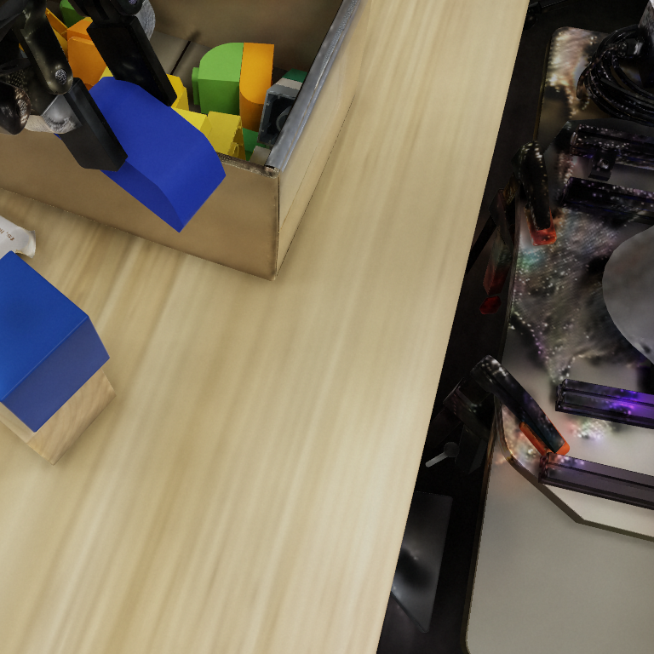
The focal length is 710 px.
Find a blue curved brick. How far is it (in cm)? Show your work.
Pixel: (160, 172)
Edges: (117, 183), (175, 111)
Span in the image = √((175 − 117)² + (183 − 111)²) = 92 px
Real span ≈ 3.7 cm
Depth = focal length × real span / span in the image = 710 × 3.7 / 92 = 28.6 cm
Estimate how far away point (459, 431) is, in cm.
144.1
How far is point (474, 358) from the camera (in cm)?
150.4
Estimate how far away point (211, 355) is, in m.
0.41
